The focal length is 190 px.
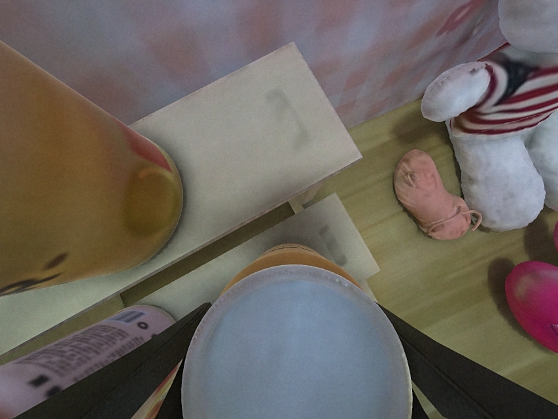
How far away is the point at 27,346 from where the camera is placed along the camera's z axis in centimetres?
16.3

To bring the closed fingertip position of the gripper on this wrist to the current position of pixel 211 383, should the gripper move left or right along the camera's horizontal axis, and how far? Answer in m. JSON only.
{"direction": "left", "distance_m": 0.021}

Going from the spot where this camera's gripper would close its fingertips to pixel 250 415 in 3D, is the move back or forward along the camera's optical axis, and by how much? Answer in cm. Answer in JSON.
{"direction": "back", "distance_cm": 3.8}

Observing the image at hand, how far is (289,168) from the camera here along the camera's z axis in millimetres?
91

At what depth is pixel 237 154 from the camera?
93 mm

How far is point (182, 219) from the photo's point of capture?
0.091 metres

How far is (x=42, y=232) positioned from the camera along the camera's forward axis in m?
0.043

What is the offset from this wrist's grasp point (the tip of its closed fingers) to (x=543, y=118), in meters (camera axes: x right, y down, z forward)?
(0.280, -0.146, 0.108)

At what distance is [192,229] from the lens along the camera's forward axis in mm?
90

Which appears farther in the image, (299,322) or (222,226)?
(222,226)

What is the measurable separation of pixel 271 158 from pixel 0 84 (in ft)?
0.238

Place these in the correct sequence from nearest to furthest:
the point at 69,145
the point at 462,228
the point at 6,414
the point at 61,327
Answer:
the point at 69,145 < the point at 6,414 < the point at 61,327 < the point at 462,228

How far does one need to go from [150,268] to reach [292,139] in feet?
0.287

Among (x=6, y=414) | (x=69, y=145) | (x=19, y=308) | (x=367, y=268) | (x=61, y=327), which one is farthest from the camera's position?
(x=61, y=327)

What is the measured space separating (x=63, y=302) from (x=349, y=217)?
0.535 ft

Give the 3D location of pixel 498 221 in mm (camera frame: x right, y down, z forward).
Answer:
(255, 13, 218)

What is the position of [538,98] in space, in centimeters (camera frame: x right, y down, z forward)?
(23.8, -10.2, 17.0)

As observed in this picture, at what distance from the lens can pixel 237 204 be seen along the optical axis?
0.090m

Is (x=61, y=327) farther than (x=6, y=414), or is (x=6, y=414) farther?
(x=61, y=327)

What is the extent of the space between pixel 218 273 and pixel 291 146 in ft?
0.353

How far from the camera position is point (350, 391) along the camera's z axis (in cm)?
5.1

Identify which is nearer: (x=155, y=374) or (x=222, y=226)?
(x=155, y=374)

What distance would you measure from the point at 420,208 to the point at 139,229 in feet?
0.867

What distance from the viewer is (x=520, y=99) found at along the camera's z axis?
17.2cm

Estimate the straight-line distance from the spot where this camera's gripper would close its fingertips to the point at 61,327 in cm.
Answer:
23.6

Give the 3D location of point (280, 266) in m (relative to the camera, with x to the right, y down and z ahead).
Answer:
(0.001, 0.016, 0.055)

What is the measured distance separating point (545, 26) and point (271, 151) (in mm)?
226
